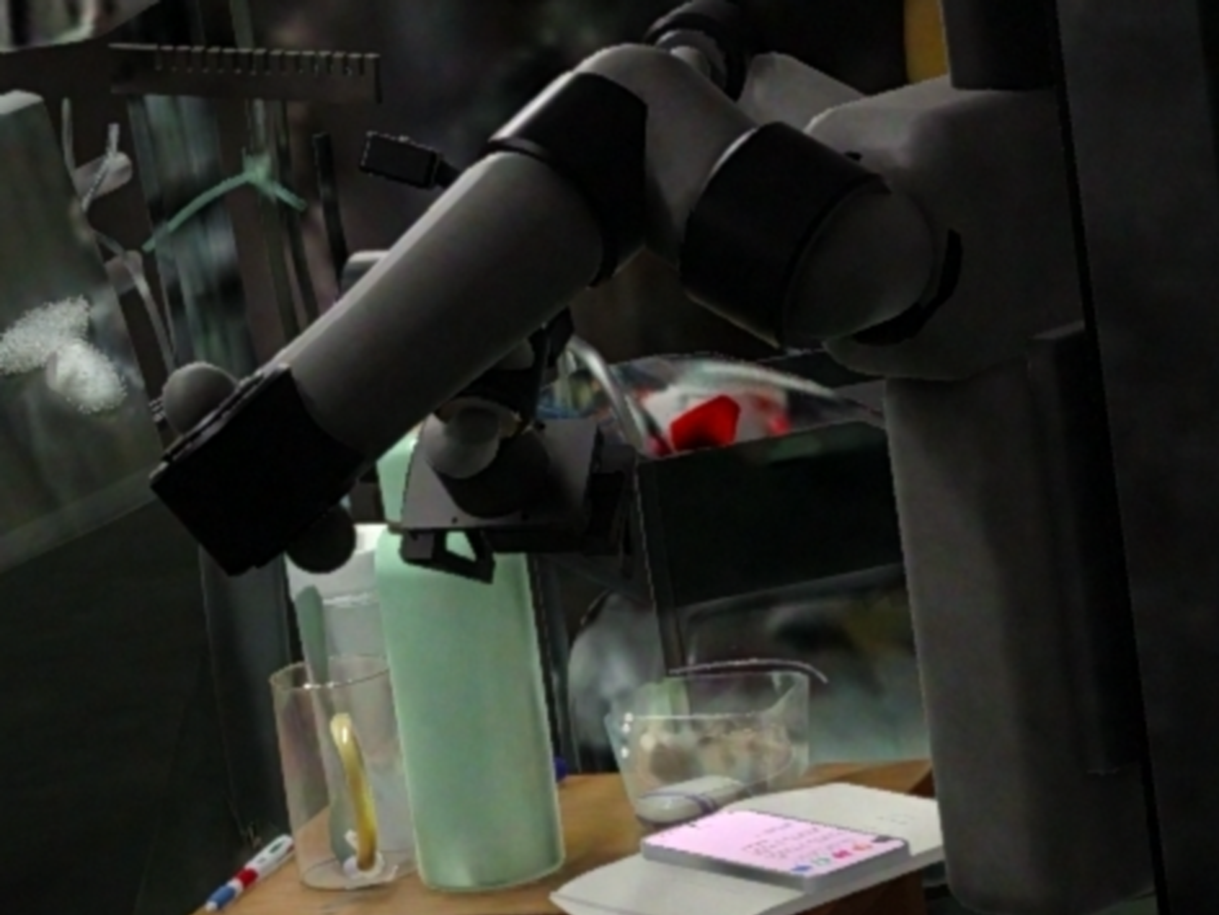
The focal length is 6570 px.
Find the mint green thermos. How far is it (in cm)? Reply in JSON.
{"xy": [494, 768], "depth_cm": 361.0}
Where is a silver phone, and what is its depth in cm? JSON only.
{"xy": [856, 854], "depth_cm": 354.2}
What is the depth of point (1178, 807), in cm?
321.5
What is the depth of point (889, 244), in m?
3.119
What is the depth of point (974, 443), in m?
3.196
